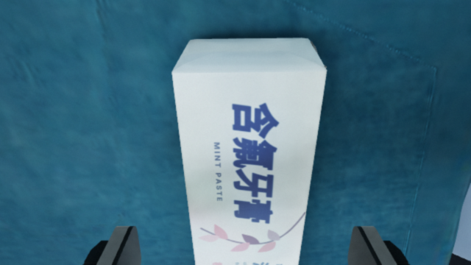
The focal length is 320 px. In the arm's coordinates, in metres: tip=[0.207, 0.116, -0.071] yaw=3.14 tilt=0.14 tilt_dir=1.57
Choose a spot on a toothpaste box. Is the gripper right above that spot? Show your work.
Toothpaste box: pixel (219, 90)
Where the gripper would land: (243, 206)
Error right in the image ~ -0.010 m
Error up in the image ~ 0.058 m
Image right, in the arm's axes = (cos(yaw), sin(yaw)) = (cos(3.14), sin(3.14)) = (-1.000, 0.002)
Image up, in the arm's axes = (-sin(yaw), cos(yaw)) = (-0.002, -1.000)
Move = error right * image right + error up * image up = -0.010 * (-1.000, 0.002) + 0.058 * (-0.002, -1.000) = (0.010, -0.058) m
Goal = tip + move = (0.207, 0.116) + (0.010, -0.058) = (0.217, 0.058) m
Distance to move = sqrt(0.010**2 + (-0.058)**2) = 0.059 m
Lined up (within 0.02 m)? 0.059 >= 0.02, so no
